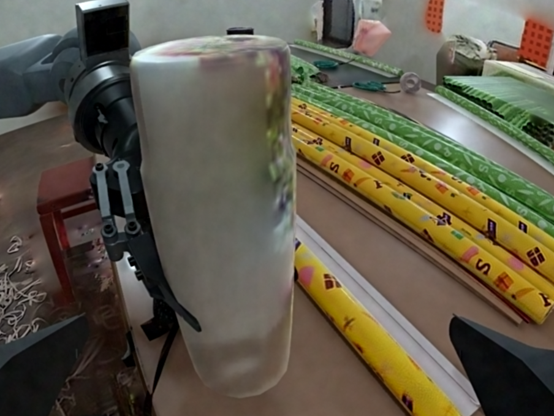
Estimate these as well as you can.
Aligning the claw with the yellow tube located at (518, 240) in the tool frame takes 27.9 centimeters right and 5.5 centimeters down.
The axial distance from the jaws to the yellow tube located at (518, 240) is 24.4 centimeters.
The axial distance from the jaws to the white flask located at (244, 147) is 2.9 centimeters.
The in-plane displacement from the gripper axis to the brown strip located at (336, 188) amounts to 9.1 centimeters right and 3.0 centimeters down.
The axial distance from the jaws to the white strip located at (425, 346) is 16.8 centimeters.
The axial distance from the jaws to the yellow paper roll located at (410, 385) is 11.4 centimeters.
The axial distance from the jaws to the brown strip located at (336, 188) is 41.7 centimeters.
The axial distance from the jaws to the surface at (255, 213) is 3.7 centimeters.
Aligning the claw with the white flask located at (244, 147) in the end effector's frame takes 0.8 centimeters left and 4.4 centimeters up.
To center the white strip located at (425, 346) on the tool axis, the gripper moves 13.9 centimeters right and 13.1 centimeters down.
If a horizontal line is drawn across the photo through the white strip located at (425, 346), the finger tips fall above it.
